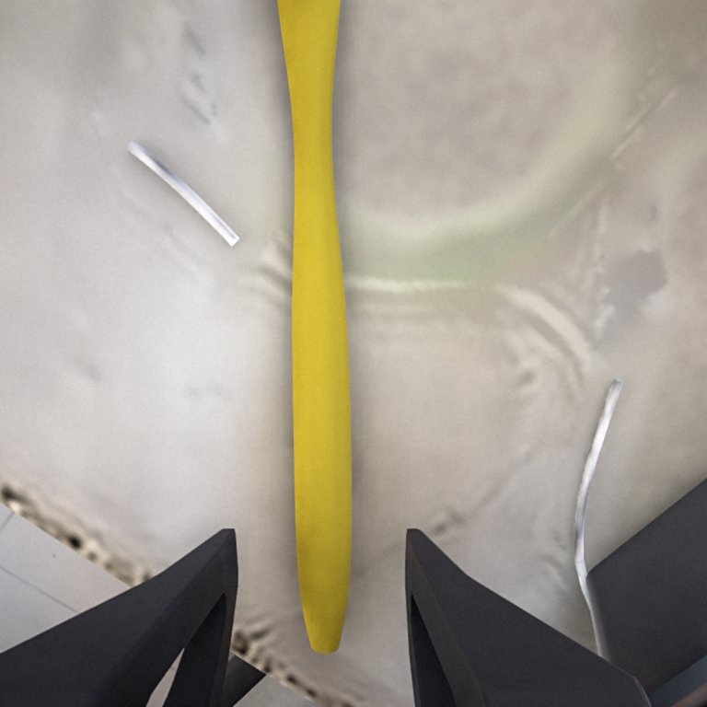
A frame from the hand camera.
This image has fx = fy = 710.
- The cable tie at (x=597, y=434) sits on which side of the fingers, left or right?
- right
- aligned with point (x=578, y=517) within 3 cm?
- no
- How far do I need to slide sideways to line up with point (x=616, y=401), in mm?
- 64 mm to the right
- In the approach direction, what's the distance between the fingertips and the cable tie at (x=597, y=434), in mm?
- 8 mm
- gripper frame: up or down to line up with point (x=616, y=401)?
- up
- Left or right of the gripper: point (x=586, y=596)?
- right
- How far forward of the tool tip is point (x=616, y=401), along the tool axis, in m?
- 0.008 m
